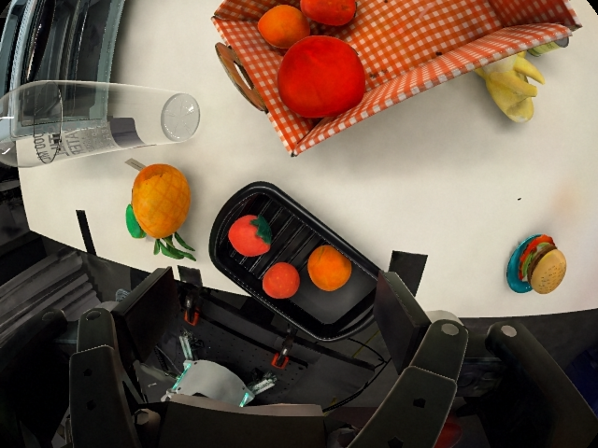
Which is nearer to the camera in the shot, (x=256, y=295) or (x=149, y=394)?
(x=256, y=295)

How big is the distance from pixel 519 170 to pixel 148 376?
117.0cm

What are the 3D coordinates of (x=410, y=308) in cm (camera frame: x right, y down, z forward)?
(3.4, 2.6, 6.9)

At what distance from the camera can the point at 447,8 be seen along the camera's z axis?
0.474ft

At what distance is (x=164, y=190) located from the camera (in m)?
0.28

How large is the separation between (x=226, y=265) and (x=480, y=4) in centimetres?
43.8

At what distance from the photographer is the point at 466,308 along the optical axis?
318 millimetres

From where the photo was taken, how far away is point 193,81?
0.955ft

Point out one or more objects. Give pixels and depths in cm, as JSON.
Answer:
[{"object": "toy hamburger", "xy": [539, 255], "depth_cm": 22.8}, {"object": "red toy strawberry", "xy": [255, 239], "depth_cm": 29.3}, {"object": "clear water bottle", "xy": [168, 118], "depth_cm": 24.1}, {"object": "orange toy fruit", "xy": [335, 273], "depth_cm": 29.1}, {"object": "orange toy pineapple", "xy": [161, 205], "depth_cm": 28.0}]

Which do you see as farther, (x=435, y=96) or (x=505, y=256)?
(x=505, y=256)

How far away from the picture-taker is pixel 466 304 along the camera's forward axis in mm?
316

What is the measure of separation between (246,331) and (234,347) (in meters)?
0.06

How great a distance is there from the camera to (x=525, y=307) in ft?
0.96

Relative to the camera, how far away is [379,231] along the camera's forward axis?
0.31 meters

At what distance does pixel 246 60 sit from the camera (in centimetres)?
20.2

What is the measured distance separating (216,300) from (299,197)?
0.30 metres

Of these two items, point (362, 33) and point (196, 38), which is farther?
point (196, 38)

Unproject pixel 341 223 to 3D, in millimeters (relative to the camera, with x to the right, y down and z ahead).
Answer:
(54, -1, 317)
